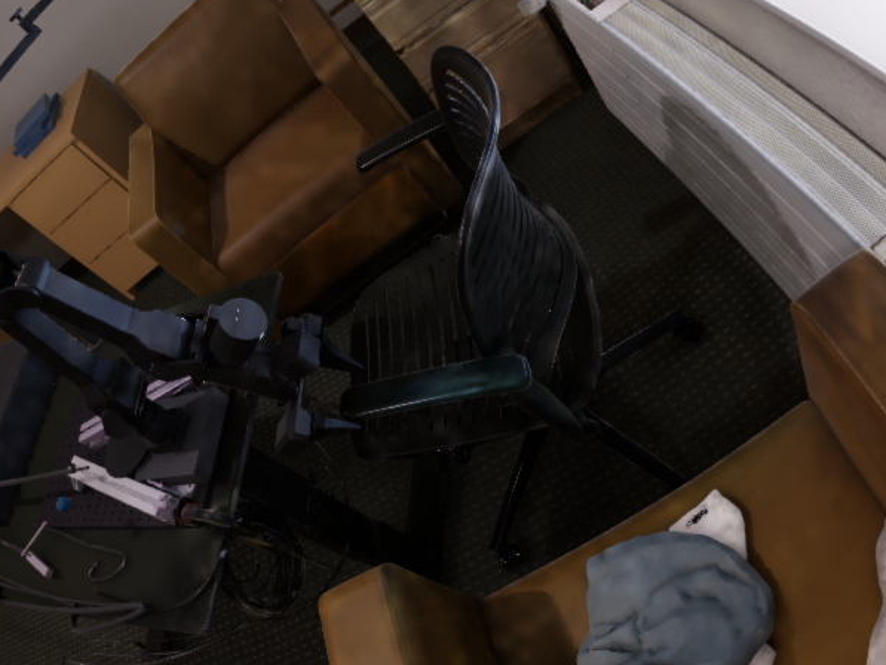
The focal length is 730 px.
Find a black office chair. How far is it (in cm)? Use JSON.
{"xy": [523, 253], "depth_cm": 98.1}
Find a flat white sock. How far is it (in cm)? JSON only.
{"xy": [727, 523], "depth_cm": 77.8}
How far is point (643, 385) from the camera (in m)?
1.47
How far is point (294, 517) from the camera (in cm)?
114.5
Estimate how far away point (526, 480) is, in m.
1.37
